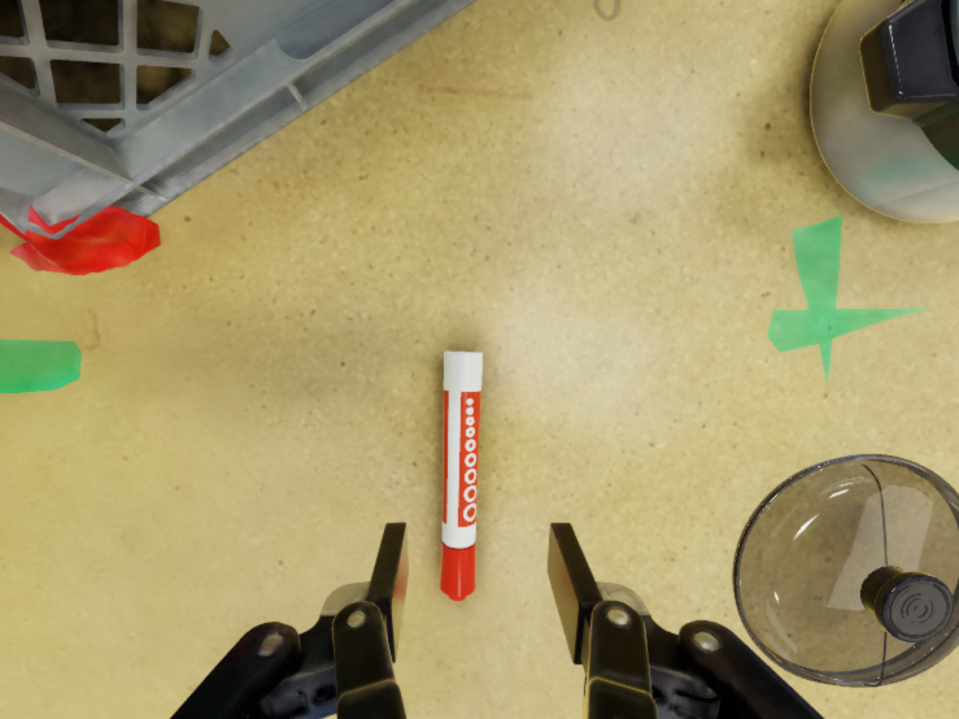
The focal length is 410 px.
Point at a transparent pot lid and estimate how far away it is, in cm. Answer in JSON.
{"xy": [855, 524], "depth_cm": 19.0}
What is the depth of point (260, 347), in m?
0.199
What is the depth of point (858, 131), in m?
0.167
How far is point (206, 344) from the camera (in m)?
0.198
